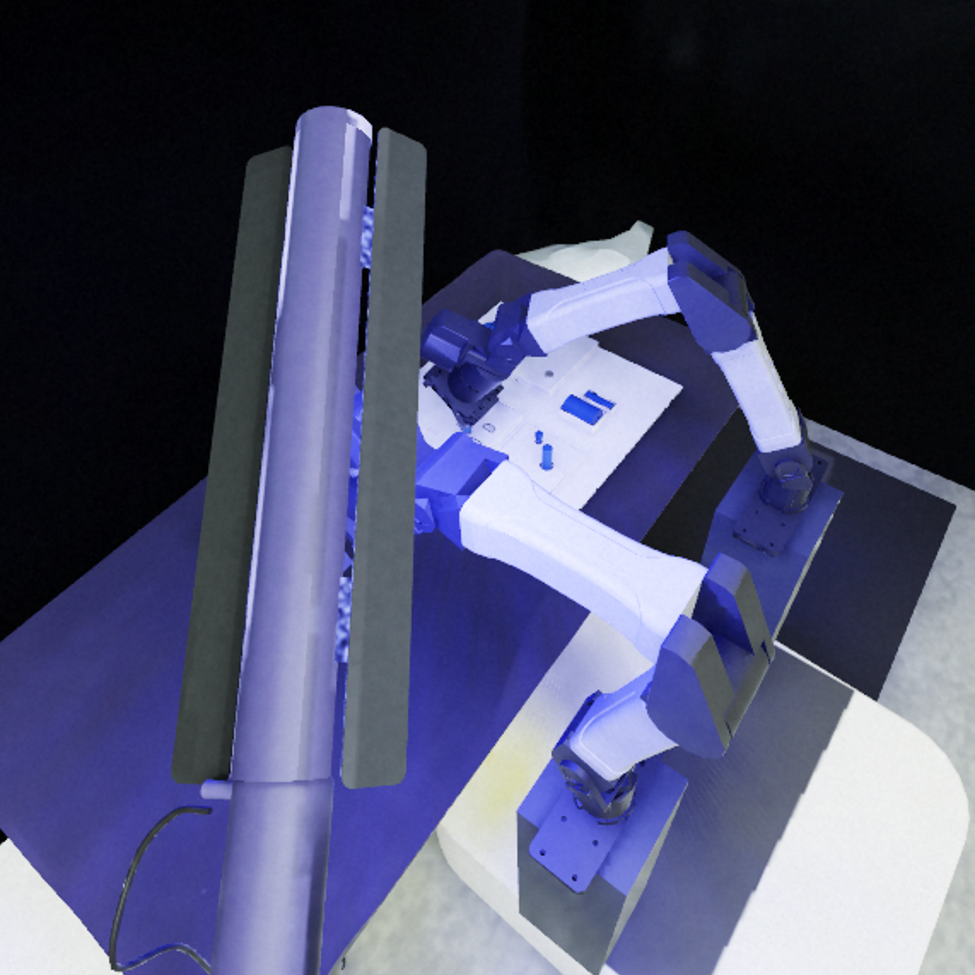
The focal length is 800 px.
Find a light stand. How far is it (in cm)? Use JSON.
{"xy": [284, 537], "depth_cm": 36.9}
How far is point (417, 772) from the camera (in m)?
0.908
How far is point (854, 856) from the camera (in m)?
1.267
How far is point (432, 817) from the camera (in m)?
0.874
